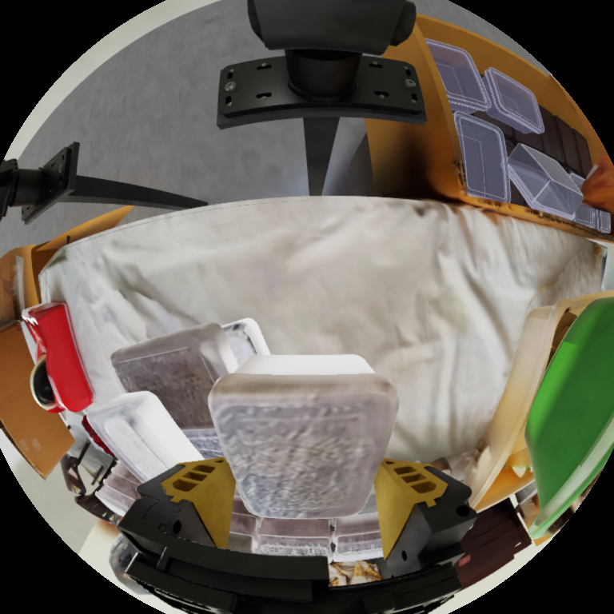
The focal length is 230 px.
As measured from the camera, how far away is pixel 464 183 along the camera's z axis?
173 mm

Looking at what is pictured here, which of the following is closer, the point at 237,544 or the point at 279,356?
the point at 279,356

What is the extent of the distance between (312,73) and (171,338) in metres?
0.23

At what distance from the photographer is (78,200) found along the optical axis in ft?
0.86

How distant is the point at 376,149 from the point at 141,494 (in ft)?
1.82

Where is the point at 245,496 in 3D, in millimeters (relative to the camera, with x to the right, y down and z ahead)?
(-41, 126, 115)

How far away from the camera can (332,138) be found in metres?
0.27

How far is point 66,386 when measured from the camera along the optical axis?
237 mm

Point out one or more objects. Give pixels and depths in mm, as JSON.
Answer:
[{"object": "packed box", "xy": [287, 451], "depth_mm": 103}, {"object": "red tape dispenser", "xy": [65, 368], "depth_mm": 239}, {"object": "empty box", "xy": [531, 176], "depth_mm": 171}]

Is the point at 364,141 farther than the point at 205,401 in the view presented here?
Yes

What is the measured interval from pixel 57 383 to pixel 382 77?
0.62 m

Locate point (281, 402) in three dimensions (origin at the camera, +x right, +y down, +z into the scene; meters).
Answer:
(-0.011, 0.040, 0.091)

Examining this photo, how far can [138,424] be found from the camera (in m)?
0.13

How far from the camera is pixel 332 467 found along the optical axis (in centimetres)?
10.8

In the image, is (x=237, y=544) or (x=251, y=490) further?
(x=237, y=544)

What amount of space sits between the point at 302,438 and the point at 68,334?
0.45m

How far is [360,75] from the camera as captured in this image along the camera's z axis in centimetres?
14.0

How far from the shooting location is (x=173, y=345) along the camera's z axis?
15.0 centimetres
